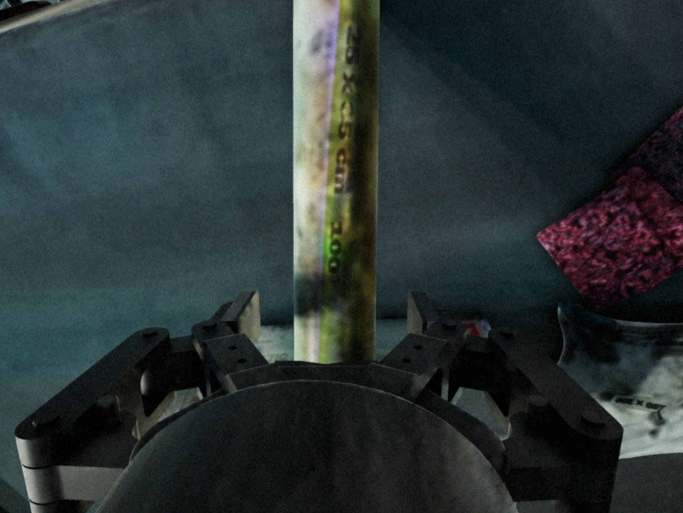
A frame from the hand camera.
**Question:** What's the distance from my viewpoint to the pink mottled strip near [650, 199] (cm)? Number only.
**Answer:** 26.3

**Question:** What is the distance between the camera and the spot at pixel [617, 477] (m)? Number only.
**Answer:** 0.421

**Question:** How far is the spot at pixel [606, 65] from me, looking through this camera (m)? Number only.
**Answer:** 0.230

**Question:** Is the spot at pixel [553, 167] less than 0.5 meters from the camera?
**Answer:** Yes

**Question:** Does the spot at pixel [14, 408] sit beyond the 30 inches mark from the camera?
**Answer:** No

